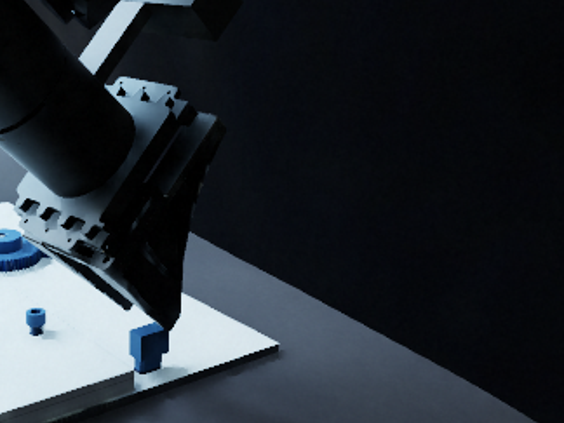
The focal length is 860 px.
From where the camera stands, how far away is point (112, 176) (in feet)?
1.372

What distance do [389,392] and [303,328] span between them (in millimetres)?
97

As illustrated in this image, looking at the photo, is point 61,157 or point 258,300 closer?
point 61,157

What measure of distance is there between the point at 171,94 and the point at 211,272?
10.73 inches

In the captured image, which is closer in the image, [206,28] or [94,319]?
[206,28]

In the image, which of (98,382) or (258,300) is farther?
(258,300)

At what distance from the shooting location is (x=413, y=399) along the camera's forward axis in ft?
1.687

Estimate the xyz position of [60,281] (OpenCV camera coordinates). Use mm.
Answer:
(-167, 52, 635)

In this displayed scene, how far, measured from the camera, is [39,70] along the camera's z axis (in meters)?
0.373

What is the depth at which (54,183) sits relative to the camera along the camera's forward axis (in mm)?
415

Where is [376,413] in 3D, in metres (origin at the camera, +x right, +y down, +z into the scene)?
(0.054, 0.115, 0.495)

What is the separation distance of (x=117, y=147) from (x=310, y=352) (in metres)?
0.217

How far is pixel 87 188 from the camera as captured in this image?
0.418 meters

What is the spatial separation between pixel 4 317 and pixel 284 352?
18.3 centimetres

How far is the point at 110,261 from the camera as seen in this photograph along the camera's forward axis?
411mm

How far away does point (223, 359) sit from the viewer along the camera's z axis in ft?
1.742

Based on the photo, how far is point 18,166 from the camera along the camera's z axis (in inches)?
38.48
